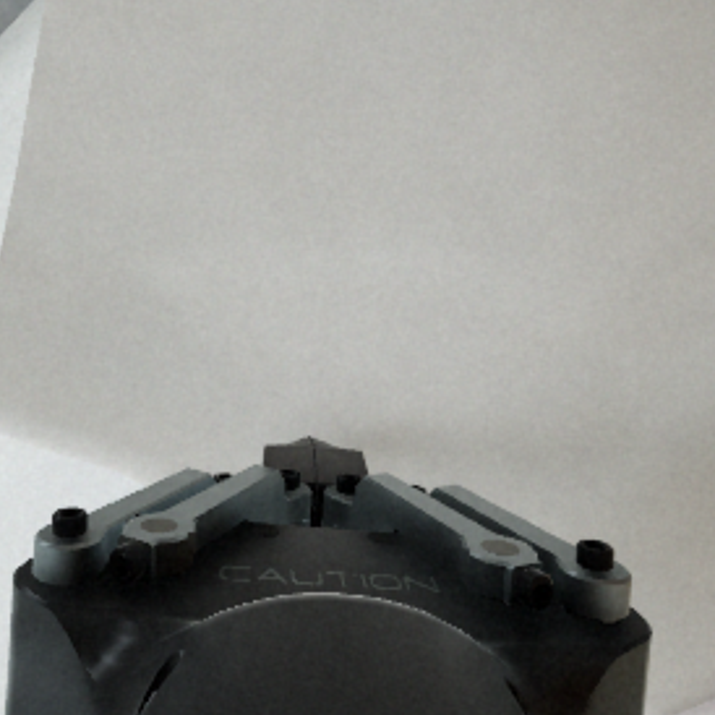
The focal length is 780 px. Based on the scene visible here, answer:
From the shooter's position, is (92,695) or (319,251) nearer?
(92,695)

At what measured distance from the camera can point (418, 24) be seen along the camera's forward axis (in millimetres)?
141

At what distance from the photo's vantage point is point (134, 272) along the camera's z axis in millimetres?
209

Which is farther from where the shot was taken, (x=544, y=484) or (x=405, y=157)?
(x=544, y=484)

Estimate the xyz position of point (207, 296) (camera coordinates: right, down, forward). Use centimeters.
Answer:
(-4.1, -1.7, 21.2)

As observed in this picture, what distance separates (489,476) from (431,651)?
15.1cm

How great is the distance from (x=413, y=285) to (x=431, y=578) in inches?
3.28

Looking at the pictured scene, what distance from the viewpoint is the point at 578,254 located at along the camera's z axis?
178mm

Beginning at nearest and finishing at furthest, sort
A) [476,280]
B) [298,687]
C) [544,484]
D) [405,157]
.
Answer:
[298,687], [405,157], [476,280], [544,484]

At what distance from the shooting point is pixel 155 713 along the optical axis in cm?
8.5

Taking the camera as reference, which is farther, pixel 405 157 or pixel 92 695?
pixel 405 157

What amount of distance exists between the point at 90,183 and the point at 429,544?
0.117 m

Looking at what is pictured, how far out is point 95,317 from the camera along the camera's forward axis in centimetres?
22.2

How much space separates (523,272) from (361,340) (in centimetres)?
4.8

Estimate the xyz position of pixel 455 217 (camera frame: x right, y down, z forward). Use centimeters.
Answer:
(2.2, -3.2, 17.7)

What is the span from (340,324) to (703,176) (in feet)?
0.305

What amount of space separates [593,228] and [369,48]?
63mm

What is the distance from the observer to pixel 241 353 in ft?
0.736

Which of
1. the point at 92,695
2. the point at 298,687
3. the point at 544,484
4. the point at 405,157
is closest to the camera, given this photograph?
the point at 298,687

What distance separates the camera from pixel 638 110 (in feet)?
0.488

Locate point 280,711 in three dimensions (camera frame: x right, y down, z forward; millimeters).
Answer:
(-7, 30, 73)

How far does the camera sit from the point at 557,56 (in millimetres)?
142

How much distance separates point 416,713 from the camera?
0.074 m
